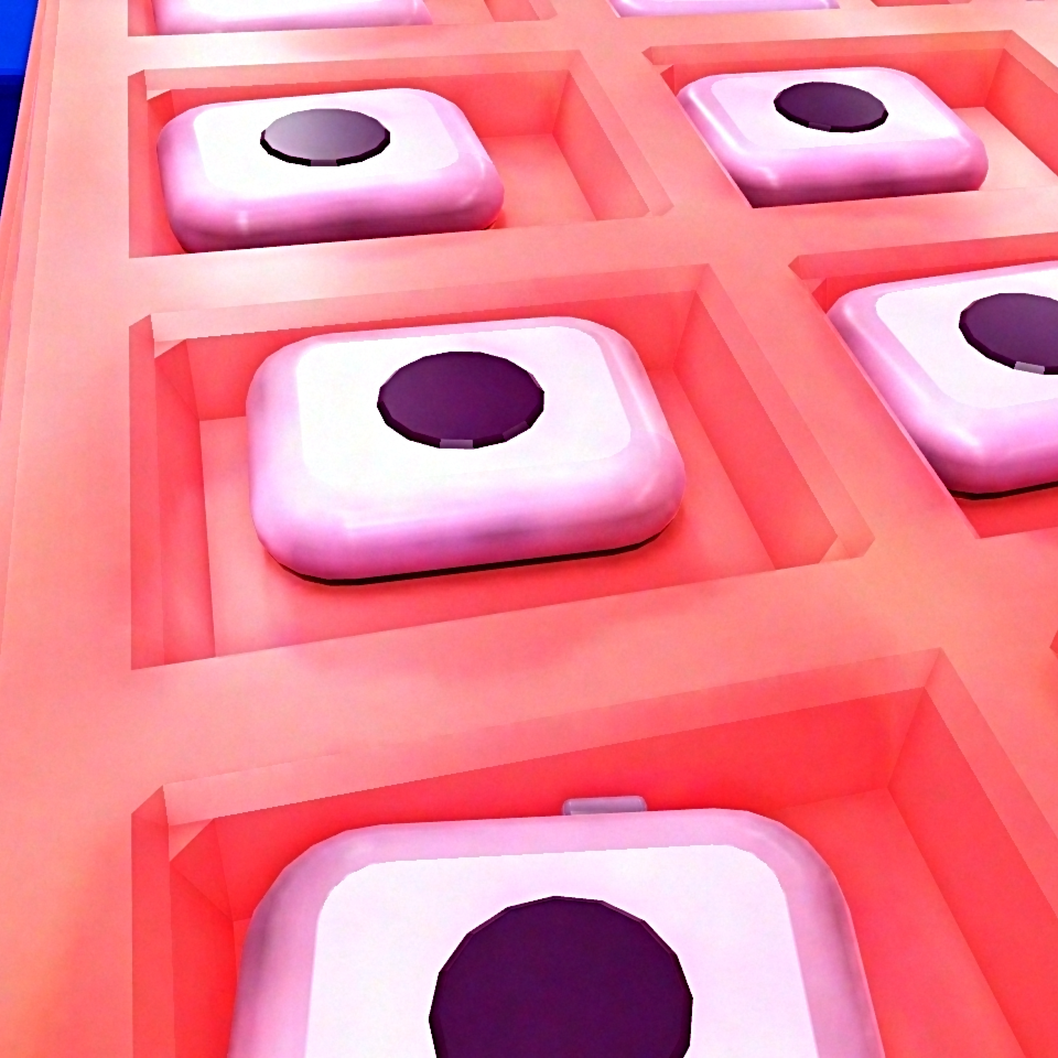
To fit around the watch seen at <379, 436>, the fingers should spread 44 mm.
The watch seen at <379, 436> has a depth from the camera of 144 mm.
